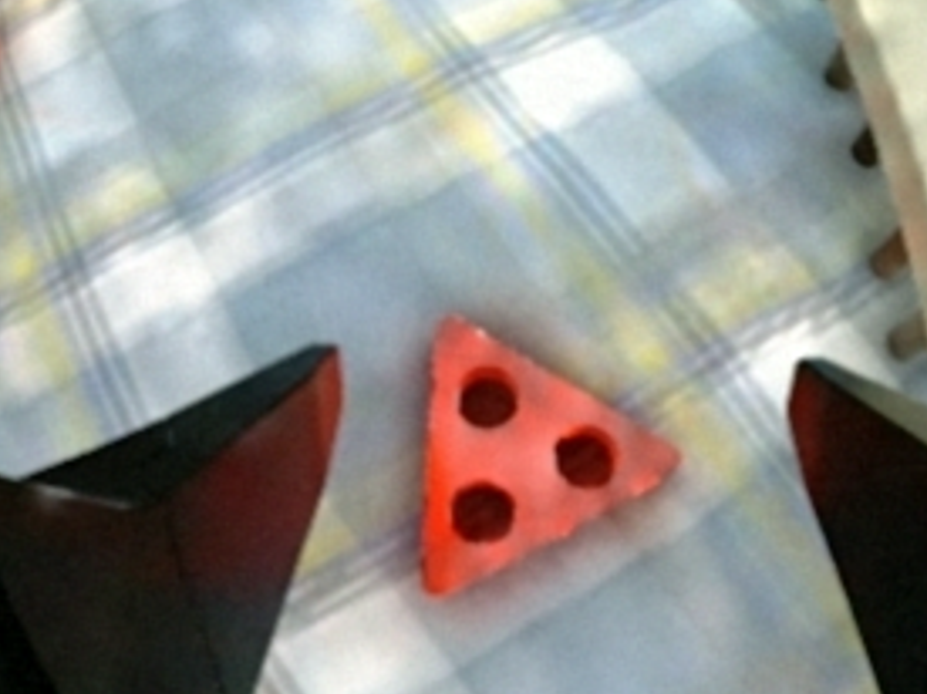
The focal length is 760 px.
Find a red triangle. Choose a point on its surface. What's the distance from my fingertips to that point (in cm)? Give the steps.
Where the fingertips would meet: pixel (570, 386), depth ≈ 11.1 cm
Red triangle: pixel (527, 473), depth ≈ 13.4 cm
Forward = object depth − fingertip depth = 13.4 − 11.1 = 2.3 cm
Right of the fingertips ≈ -0.6 cm
Down from the fingertips ≈ 2.0 cm
Straight-line distance = √(forward² + right² + down²) = √(2.3² + (-0.6)² + 2.0²) = 3.1 cm
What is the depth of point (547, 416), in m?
0.14
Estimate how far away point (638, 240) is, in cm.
16.2
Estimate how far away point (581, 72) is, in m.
0.18
